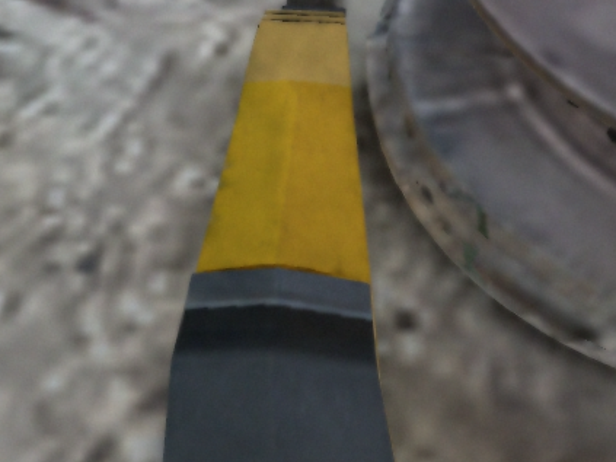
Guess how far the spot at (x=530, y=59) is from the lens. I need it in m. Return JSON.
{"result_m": 0.088}
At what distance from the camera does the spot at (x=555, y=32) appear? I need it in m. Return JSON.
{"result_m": 0.090}
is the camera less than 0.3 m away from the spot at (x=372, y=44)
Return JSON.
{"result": true}
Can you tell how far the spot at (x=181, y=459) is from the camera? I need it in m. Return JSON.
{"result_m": 0.091}
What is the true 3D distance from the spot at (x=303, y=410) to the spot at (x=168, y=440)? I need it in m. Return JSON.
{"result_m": 0.016}
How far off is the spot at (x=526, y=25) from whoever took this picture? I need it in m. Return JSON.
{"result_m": 0.090}
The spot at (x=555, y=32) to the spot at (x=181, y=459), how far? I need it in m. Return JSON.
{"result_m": 0.063}
